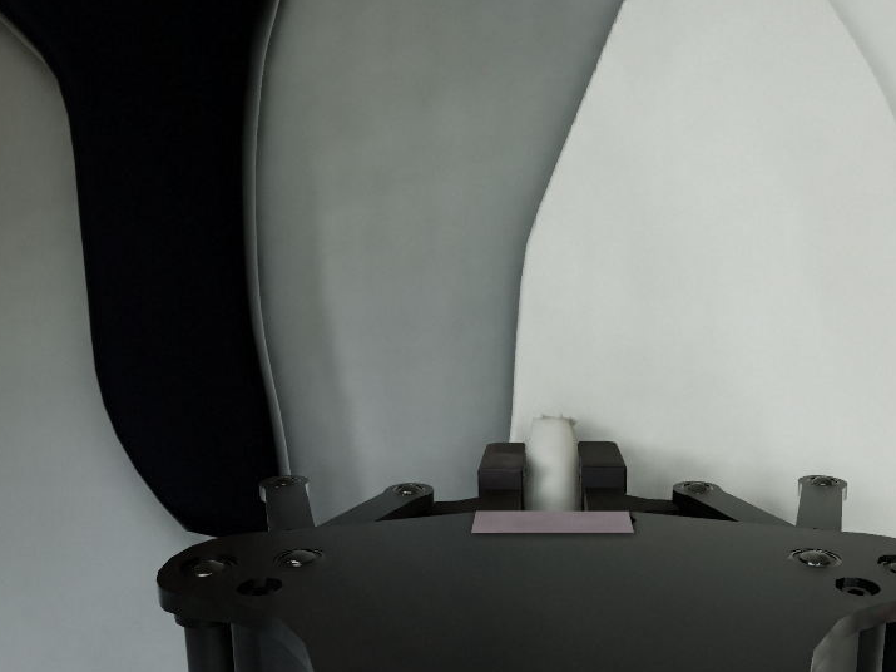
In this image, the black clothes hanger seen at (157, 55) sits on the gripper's left.
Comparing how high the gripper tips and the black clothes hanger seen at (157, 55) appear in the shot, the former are lower.
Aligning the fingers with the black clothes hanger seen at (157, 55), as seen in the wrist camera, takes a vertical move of 8.3 cm up.
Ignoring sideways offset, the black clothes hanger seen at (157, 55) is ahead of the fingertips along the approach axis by 4.6 cm.
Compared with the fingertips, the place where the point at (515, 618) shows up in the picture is lower.
